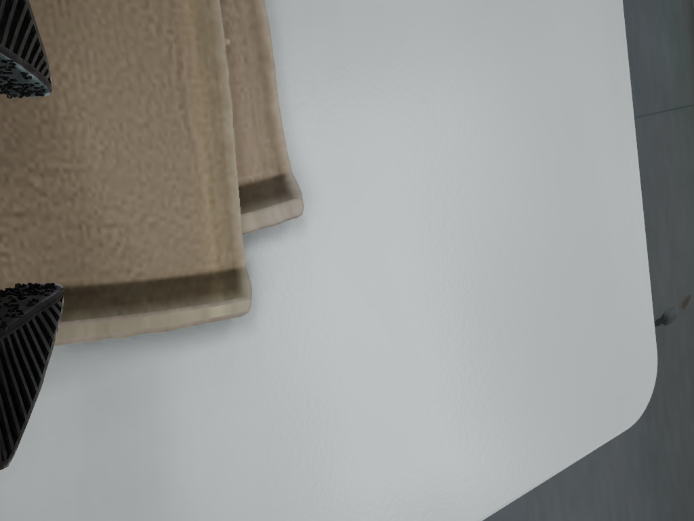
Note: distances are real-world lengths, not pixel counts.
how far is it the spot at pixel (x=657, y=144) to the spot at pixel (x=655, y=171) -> Estimated: 6.6 centimeters.
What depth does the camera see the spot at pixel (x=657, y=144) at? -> It's 185.8 centimeters away.
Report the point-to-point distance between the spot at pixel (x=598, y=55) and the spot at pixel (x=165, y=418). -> Around 30.9 centimeters, point to point.
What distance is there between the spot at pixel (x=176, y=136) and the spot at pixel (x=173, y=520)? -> My estimate is 14.7 centimeters.
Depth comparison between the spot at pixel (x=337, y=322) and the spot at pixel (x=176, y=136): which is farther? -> The farther one is the spot at pixel (x=337, y=322).
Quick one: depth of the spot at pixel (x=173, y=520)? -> Close to 29.6 centimeters.
